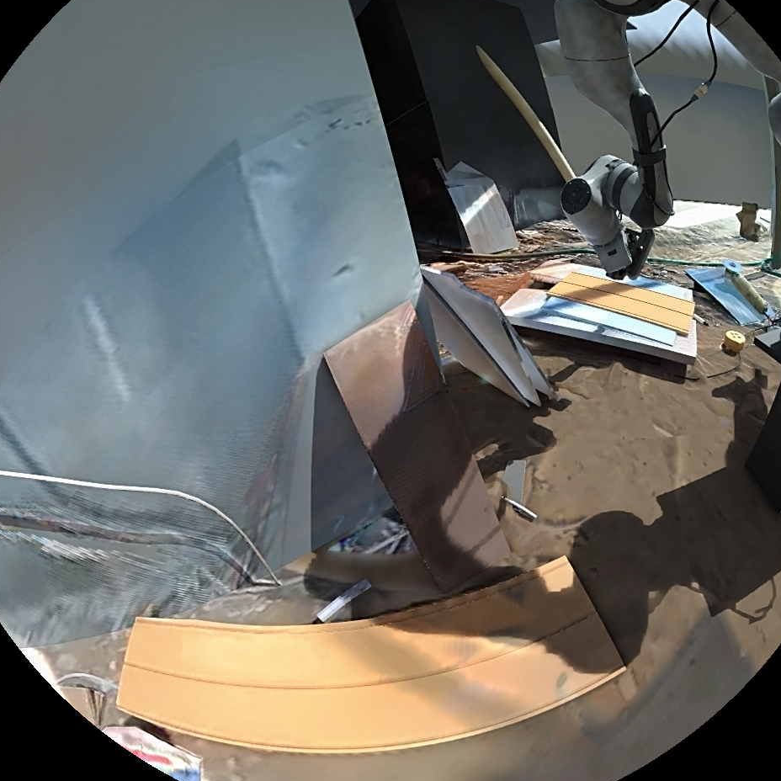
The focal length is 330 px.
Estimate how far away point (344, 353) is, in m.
0.409
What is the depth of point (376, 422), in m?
0.405
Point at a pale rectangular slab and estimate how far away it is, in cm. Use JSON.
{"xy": [682, 350], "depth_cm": 59.7}
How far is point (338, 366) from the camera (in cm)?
40.5
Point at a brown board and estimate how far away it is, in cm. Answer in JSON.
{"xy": [401, 440], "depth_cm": 40.7}
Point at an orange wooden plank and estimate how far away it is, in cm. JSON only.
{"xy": [677, 319], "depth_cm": 67.7}
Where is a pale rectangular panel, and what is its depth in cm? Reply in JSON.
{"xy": [494, 220], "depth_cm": 161.1}
